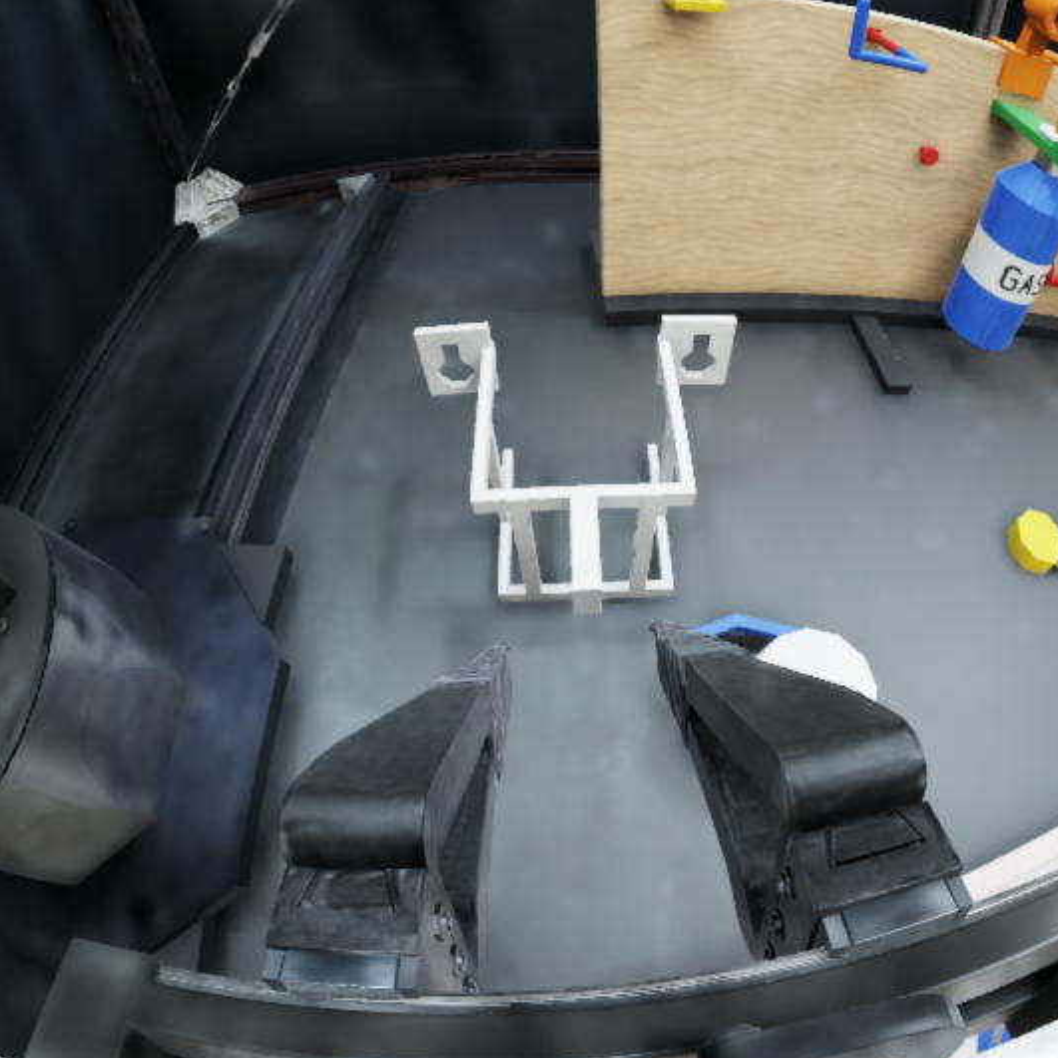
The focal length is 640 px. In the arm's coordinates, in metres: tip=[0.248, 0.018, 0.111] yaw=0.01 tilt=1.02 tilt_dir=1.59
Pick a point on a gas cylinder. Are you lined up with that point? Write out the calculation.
Gas cylinder: pixel (1029, 194)
Going straight down, the gripper lands at: (583, 731)
Offset right in the image ≈ 0.224 m
Offset up in the image ≈ 0.173 m
Image right, in the arm's axes = (cos(yaw), sin(yaw)) = (cos(0.01), sin(0.01)) = (1.000, 0.010)
Image up, in the arm's axes = (-sin(yaw), cos(yaw)) = (-0.010, 1.000)
Move = offset right × image right + offset up × image up = 0.224 × (1.000, 0.010) + 0.173 × (-0.010, 1.000) = (0.222, 0.175) m
New position = tip + move = (0.248, 0.018) + (0.222, 0.175) = (0.470, 0.193) m
Length of the move = √(0.222² + 0.175²) = 0.283 m
Lined up (within 0.02 m)? 0.283 ≥ 0.02, so no
